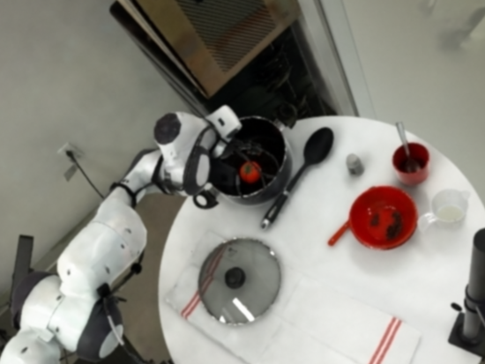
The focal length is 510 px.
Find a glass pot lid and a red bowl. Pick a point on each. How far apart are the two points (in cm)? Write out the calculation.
Glass pot lid: at (227, 278), depth ≈ 136.2 cm
Red bowl: at (365, 234), depth ≈ 128.6 cm
Difference across the image ≈ 36.7 cm
Depth difference = 136.2 - 128.6 = 7.6 cm
Distance = sqrt(difference across the image^2 + depth difference^2) = sqrt(36.7^2 + 7.6^2) = 37.5 cm
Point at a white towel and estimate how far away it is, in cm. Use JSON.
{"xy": [306, 335], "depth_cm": 129.3}
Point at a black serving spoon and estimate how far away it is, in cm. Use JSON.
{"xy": [319, 152], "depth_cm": 143.8}
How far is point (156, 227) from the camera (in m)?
2.489
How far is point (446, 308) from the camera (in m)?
1.186
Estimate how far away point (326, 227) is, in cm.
136.3
